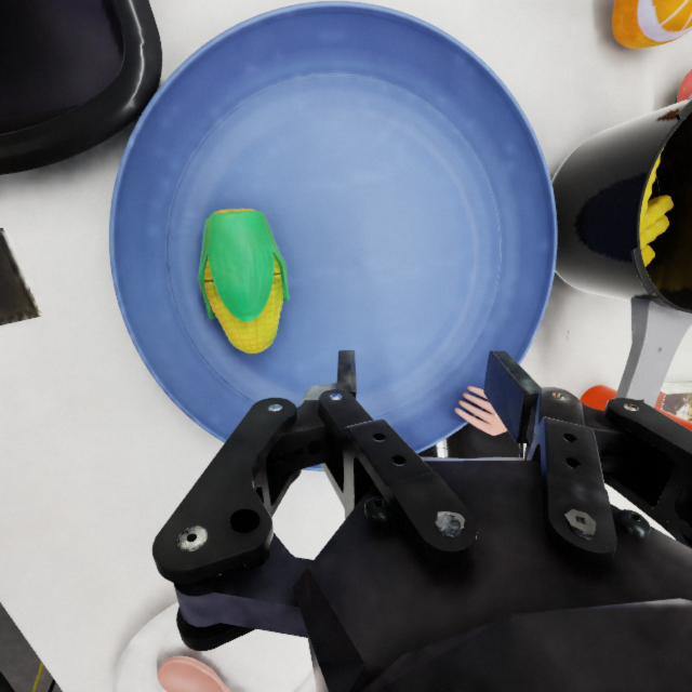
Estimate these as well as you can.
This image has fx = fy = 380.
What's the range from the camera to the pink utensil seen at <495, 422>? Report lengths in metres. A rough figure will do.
About 0.25 m.

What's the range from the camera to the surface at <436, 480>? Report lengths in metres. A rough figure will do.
About 0.08 m.

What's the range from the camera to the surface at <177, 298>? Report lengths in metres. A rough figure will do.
About 0.22 m.

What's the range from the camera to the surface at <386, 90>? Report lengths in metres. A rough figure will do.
About 0.22 m.

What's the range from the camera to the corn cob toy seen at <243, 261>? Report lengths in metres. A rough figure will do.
About 0.19 m.

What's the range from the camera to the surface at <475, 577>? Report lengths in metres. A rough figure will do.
About 0.07 m.

